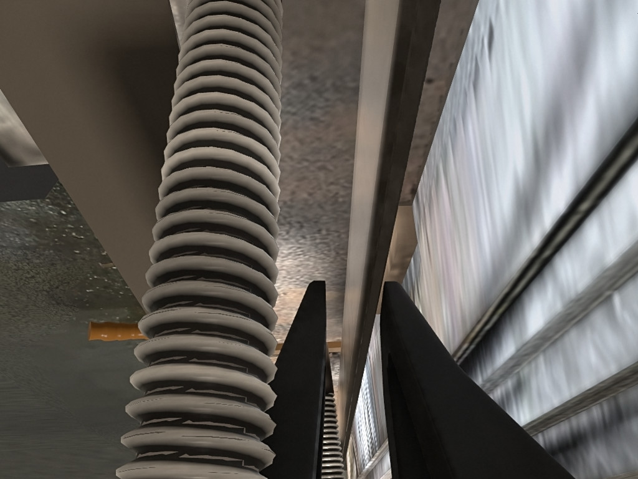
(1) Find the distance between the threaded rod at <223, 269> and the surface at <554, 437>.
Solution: 8.7 cm
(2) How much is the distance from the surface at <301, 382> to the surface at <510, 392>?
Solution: 4.7 cm
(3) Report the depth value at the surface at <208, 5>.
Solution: 6.0 cm
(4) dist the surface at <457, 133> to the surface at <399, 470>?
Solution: 6.5 cm
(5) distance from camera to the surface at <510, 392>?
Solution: 10.7 cm
